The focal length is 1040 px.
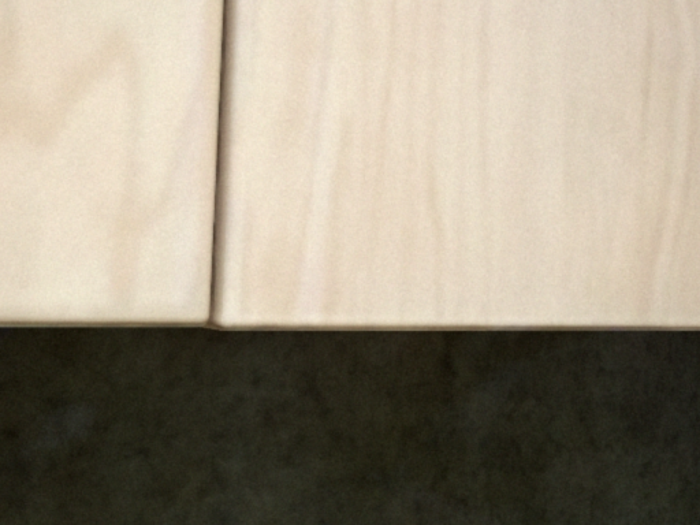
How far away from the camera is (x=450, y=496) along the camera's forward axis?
0.598 m

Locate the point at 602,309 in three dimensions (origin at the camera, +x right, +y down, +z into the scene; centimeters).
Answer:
(5.4, 1.0, 22.2)

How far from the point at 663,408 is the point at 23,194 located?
0.624 meters

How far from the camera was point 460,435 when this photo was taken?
23.65 inches

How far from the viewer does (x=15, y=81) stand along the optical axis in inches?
5.77

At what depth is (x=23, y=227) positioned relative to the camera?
0.485 ft

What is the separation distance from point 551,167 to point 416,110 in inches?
1.44

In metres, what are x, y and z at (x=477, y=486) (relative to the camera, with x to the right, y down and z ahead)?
(0.075, 0.131, 0.610)

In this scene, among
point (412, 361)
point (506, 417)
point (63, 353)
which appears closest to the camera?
point (63, 353)

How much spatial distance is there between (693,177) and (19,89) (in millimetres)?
156

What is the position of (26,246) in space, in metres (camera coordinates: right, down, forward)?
(-0.046, -0.002, 0.148)

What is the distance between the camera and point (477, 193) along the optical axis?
0.658ft

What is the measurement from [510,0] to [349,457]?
1.266ft

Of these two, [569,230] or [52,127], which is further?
[569,230]

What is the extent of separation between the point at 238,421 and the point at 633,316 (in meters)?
0.319

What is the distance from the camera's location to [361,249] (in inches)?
7.28

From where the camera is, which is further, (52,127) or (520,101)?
(520,101)

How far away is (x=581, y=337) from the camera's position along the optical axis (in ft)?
2.156

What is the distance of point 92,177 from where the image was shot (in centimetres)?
15.4

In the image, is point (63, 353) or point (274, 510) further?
point (274, 510)

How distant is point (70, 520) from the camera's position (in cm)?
46.8

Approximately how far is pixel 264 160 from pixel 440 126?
0.039 meters

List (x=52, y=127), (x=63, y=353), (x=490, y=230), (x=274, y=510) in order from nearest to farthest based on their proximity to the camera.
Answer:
(x=52, y=127), (x=490, y=230), (x=63, y=353), (x=274, y=510)
